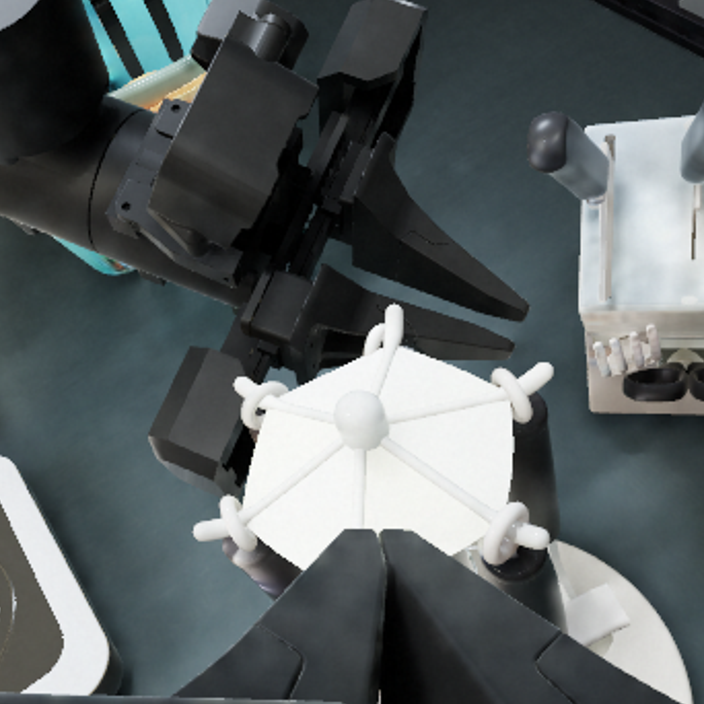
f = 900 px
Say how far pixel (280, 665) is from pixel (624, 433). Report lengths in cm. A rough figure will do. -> 35
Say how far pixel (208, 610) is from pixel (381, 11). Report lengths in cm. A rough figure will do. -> 26
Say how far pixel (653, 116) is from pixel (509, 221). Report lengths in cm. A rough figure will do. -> 10
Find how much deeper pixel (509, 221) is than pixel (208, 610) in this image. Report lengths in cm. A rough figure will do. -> 9
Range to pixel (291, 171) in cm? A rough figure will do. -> 32
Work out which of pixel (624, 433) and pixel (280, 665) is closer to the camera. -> pixel (280, 665)
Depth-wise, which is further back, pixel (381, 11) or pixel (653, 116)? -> pixel (653, 116)
